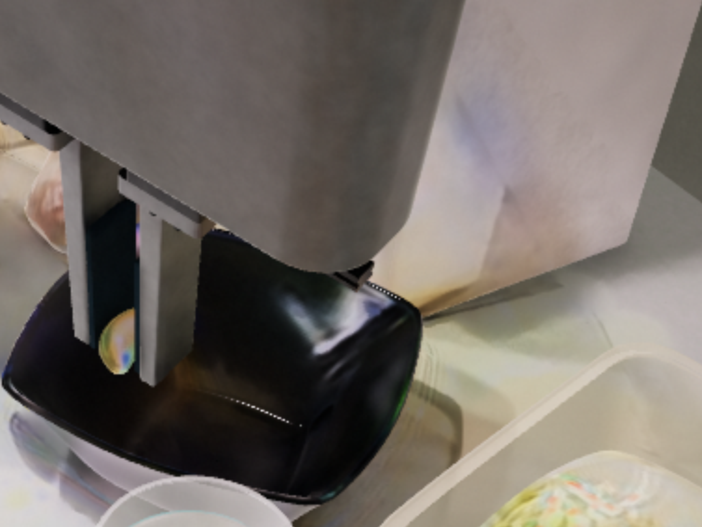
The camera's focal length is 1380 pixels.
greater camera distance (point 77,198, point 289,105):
point 77,198
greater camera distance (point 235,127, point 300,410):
point 300,410
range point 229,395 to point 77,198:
23.6 centimetres
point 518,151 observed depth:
64.4 centimetres
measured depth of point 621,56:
65.0 centimetres
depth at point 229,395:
60.7 centimetres
